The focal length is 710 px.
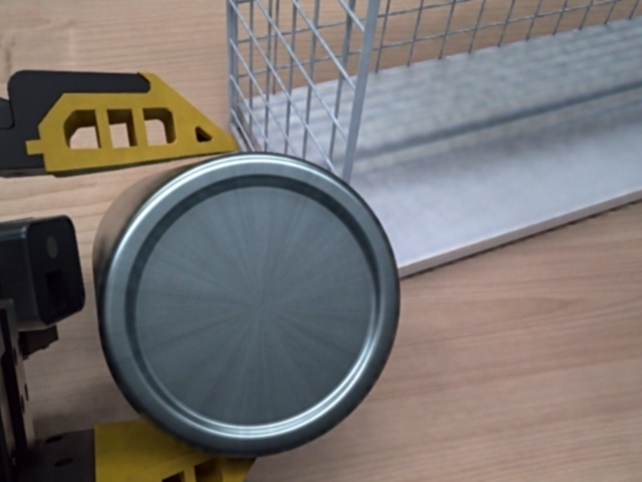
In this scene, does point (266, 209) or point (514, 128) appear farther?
point (514, 128)

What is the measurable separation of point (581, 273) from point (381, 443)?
0.162 m

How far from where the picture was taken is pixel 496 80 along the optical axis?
486 millimetres

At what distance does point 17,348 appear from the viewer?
24.0cm

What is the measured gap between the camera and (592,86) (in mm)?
491

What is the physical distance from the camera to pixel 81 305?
0.302 m

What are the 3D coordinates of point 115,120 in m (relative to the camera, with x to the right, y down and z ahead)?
(-0.066, -0.039, 0.227)

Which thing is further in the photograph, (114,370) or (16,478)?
(16,478)

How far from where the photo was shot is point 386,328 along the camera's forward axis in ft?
0.683

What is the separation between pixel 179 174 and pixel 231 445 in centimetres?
7.6

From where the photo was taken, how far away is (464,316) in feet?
1.247

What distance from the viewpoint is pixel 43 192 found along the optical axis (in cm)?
41.0

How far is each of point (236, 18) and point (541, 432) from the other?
0.886 ft

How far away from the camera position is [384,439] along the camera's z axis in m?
0.332

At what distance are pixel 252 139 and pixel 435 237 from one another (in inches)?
5.16

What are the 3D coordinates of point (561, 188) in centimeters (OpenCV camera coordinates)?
(14.6, -3.2, 42.5)

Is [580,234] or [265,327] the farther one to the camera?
[580,234]
